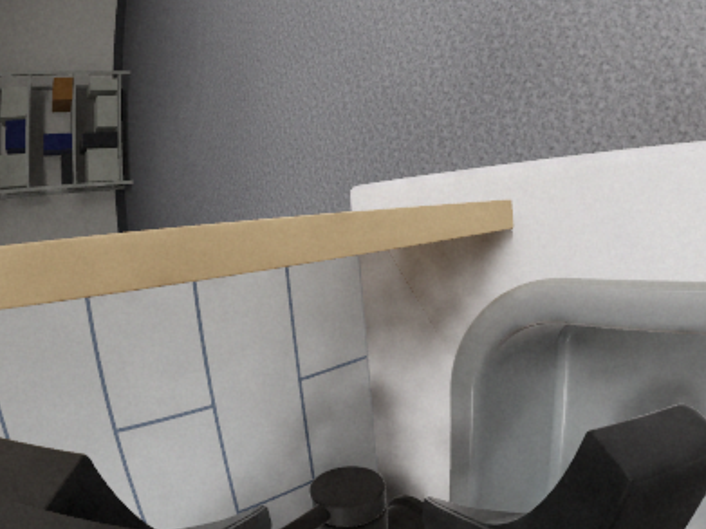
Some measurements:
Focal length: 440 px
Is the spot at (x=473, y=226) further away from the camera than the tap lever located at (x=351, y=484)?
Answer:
no
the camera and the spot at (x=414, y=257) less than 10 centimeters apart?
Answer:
no
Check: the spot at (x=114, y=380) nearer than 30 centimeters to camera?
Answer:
yes
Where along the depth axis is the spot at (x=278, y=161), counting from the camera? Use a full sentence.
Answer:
Seen from the camera, the spot at (x=278, y=161) lies at a depth of 144.6 centimeters.
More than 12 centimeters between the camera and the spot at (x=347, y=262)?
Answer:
yes
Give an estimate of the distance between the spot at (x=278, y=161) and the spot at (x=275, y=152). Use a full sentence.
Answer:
The distance separating the spot at (x=278, y=161) and the spot at (x=275, y=152) is roughly 4.0 centimeters.
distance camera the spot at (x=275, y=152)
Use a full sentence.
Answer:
Looking through the camera, the spot at (x=275, y=152) is about 145.7 centimeters away.
